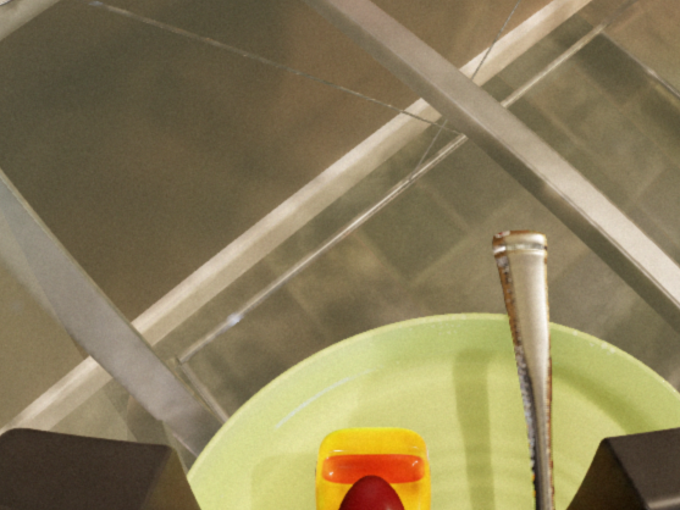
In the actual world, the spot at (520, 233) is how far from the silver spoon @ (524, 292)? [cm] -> about 1.9 cm
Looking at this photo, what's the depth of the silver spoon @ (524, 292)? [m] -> about 0.174 m
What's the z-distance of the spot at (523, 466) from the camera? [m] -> about 0.176 m
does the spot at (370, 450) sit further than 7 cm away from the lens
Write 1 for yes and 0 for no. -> 1
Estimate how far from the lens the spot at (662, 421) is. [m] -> about 0.172 m
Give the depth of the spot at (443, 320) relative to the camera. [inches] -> about 6.9 in
